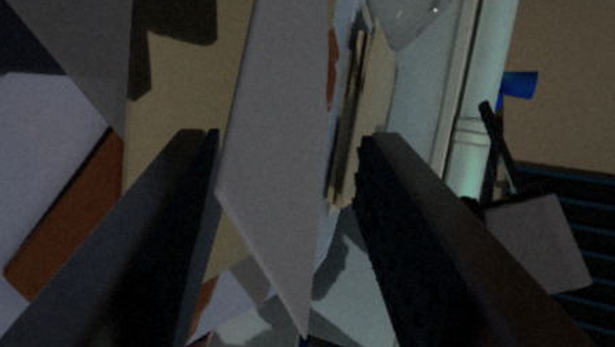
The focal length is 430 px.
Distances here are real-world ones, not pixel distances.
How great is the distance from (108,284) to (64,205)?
0.331 feet

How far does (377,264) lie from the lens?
0.240ft

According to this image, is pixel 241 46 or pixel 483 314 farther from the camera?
pixel 241 46

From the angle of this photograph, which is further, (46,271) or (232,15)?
(232,15)

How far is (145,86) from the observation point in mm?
138

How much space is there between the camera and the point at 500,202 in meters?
0.452

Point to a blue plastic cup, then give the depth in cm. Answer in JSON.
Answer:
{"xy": [517, 86], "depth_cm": 86.1}

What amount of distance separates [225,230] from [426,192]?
16.0cm

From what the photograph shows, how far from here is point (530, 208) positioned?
0.427 meters

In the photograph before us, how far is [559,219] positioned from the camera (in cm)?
42.3

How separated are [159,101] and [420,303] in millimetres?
121

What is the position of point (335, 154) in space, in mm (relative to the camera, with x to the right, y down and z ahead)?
(26, -19, 419)

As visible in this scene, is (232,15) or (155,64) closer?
(155,64)

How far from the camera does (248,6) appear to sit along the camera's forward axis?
0.194 metres

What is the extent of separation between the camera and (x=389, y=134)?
0.092 metres

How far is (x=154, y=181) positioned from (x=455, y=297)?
1.75 inches

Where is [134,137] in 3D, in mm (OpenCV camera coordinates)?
(-57, -12, 137)

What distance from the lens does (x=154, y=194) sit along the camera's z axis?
0.060 meters
